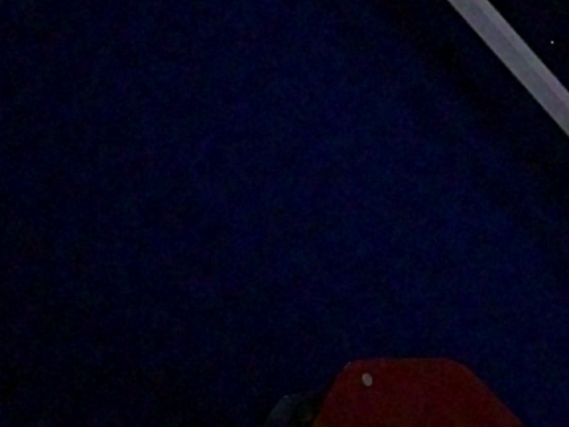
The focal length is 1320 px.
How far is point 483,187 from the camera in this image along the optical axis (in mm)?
2055

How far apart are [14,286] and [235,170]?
1.256 ft

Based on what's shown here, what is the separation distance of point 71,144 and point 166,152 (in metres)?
0.136

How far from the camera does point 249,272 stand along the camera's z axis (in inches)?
65.01

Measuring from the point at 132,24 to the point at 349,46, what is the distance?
406 mm

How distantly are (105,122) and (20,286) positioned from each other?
259mm

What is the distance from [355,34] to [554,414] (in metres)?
0.642

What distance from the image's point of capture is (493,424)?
1.318 meters

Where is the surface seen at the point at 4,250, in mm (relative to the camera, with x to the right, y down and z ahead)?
(-294, 38, 1434)

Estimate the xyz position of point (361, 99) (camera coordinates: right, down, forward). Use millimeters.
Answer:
(113, -169, 1945)

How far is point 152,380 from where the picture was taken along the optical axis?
1.489m

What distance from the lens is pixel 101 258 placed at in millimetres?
1512

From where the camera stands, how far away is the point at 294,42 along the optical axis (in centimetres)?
189.8

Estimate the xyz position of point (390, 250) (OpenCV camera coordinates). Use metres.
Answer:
(0.149, 0.052, 1.845)

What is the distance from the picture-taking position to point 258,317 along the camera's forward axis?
1.631 metres

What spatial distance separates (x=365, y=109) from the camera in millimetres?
1941

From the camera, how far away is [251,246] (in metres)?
1.672
